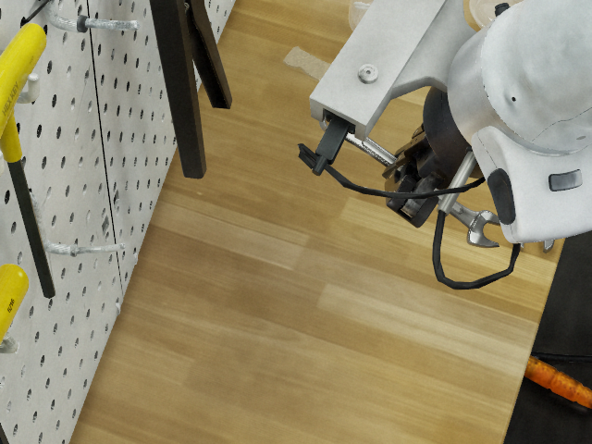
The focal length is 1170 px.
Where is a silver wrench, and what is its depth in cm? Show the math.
Position in the image: (473, 216)
Edges: (469, 244), (479, 210)
Apparent span = √((479 - 469)² + (244 - 210)²) = 35 px
True span ≈ 2.7 cm
Depth = focal length · true span / apparent span = 1170 · 2.7 / 35 = 90.3 cm
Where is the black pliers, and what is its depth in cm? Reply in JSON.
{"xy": [178, 44], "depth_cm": 72.2}
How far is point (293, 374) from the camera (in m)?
0.88
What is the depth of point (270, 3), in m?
1.16
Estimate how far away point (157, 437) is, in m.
0.83
